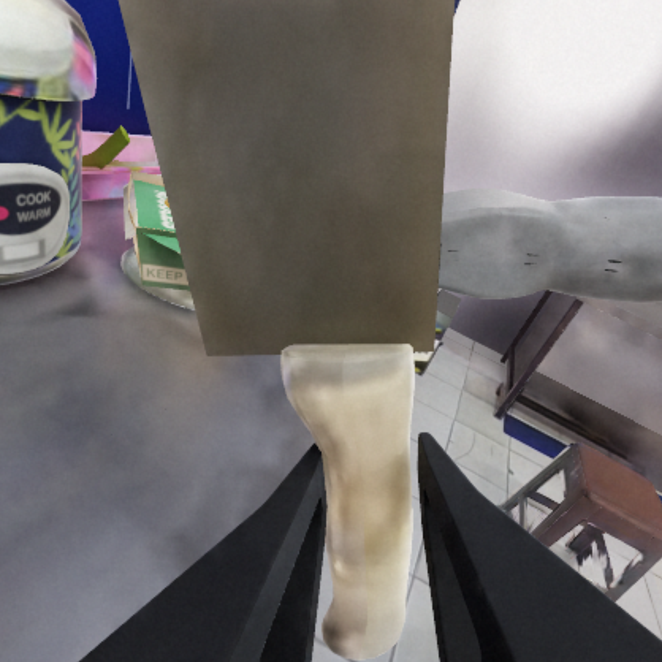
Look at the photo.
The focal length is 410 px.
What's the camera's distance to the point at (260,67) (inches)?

3.0 in

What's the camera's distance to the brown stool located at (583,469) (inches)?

44.3 in

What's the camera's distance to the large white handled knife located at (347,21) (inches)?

2.8 in

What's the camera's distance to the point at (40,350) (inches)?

15.4 in

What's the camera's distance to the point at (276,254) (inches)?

3.6 in

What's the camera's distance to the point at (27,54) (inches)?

14.1 in

